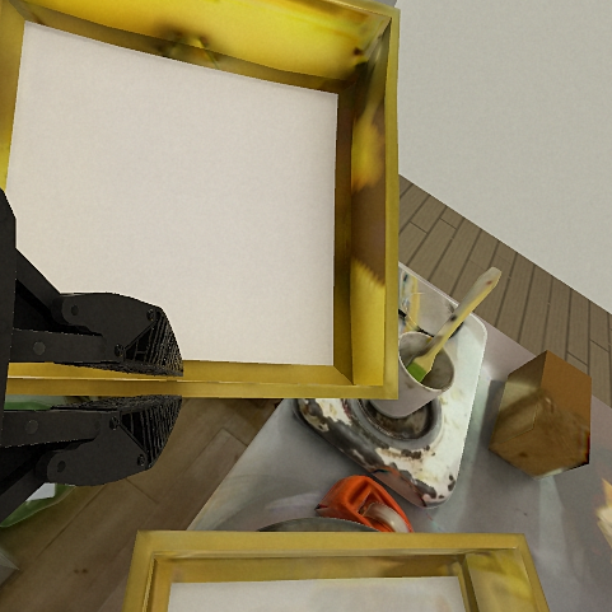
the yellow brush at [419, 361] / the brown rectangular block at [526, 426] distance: 17.8 cm
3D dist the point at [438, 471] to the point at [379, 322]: 29.1 cm
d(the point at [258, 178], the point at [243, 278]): 7.7 cm
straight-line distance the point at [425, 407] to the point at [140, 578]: 39.4 cm
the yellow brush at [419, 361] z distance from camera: 44.4 cm
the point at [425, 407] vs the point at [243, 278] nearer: the point at [243, 278]
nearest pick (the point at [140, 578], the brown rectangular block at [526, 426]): the point at [140, 578]
